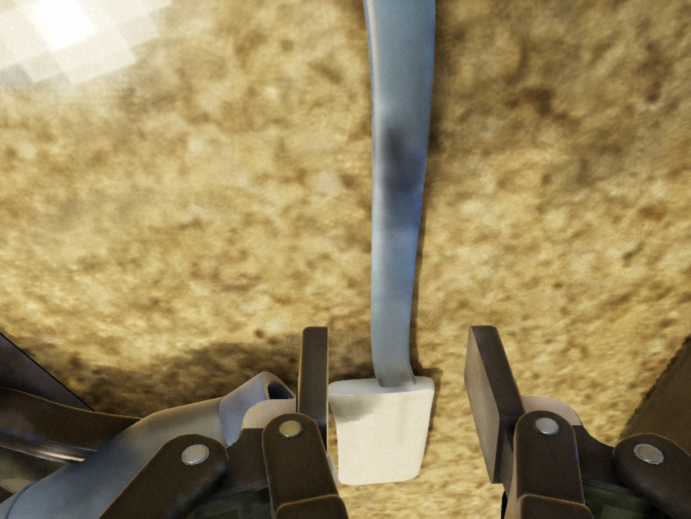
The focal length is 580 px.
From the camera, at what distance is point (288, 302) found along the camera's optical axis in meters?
0.23

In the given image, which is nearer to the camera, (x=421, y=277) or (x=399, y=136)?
(x=399, y=136)

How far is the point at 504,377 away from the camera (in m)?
0.14

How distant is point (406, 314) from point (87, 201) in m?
0.12

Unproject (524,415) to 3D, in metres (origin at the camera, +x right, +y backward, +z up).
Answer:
(0.038, -0.122, -0.033)

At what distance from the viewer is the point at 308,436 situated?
0.12 meters

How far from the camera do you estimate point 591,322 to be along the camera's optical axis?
9.66 inches

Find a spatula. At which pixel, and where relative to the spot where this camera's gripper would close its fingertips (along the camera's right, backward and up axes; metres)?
(395,401), offset (0.008, -0.094, -0.037)

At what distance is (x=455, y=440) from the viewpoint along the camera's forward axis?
0.31 meters

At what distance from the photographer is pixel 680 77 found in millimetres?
171

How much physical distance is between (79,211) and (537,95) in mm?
153

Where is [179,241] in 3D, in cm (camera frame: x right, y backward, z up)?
(-5.9, -20.7, 0.7)

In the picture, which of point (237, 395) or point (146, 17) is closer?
point (146, 17)

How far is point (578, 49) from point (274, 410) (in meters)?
0.13

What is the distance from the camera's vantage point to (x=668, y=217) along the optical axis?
0.682 ft

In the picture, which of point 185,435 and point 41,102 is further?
point 41,102

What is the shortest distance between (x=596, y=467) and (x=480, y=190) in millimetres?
103

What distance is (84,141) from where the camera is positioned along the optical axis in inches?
7.03
